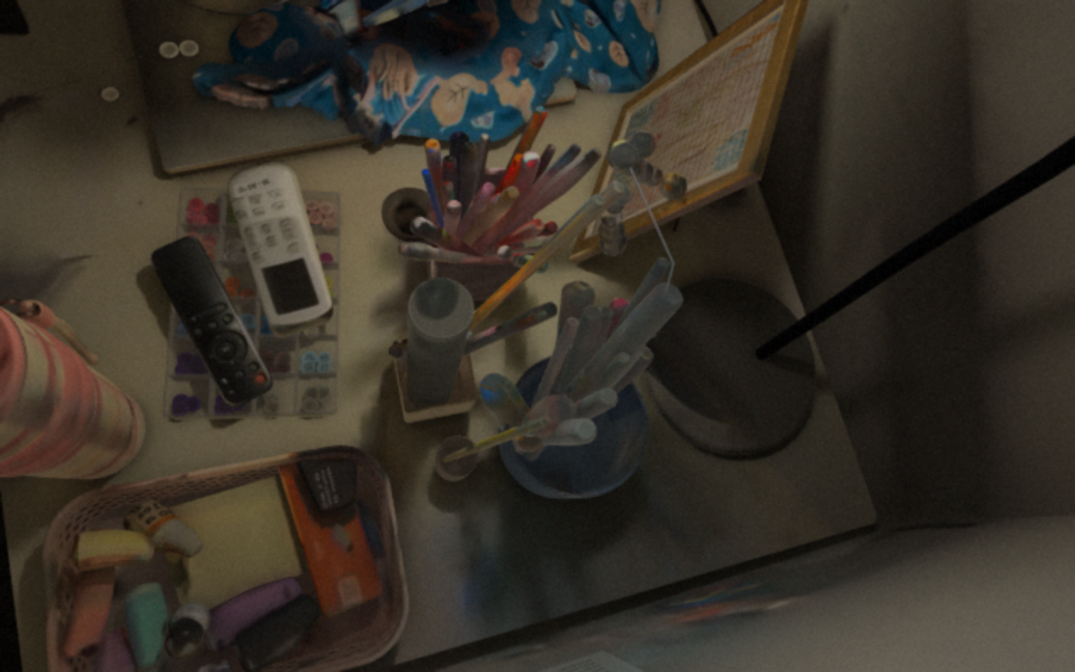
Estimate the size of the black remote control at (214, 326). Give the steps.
Real size ≈ 14.1 cm
Edges: (170, 242), (253, 399)
Apparent size = √((253 - 170)² + (399 - 242)²) = 178 px
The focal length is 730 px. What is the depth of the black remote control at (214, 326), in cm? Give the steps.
Depth = focal length · real size / apparent size = 730 · 14.1 / 178 = 57.8 cm
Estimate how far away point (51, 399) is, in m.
0.39
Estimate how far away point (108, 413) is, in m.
0.48
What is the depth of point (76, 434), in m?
0.43
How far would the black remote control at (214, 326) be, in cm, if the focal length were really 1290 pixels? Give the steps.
Depth = focal length · real size / apparent size = 1290 · 14.1 / 178 = 102.2 cm
